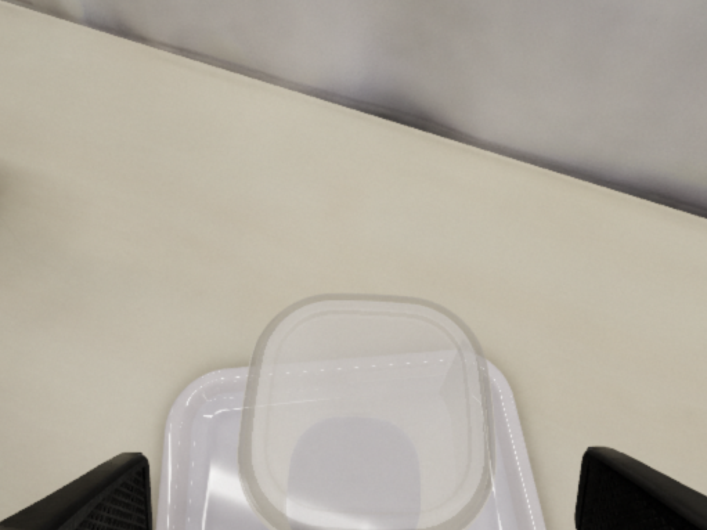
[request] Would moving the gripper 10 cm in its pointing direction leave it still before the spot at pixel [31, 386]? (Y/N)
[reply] Y.
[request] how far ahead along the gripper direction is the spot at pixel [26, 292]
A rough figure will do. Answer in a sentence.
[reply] In the pointing direction, the distance still to close between the jaws and the spot at pixel [26, 292] is 21 cm.
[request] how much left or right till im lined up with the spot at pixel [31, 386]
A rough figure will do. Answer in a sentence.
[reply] Seen from the wrist camera, the spot at pixel [31, 386] is offset from the fingertips by 19 cm left.
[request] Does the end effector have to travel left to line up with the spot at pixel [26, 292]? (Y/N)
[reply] Y.
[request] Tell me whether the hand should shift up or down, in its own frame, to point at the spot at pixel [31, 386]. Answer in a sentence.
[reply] In the tool frame, pointing straight at the spot at pixel [31, 386] requires the gripper to move down.
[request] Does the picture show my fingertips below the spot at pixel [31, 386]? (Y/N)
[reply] Y.
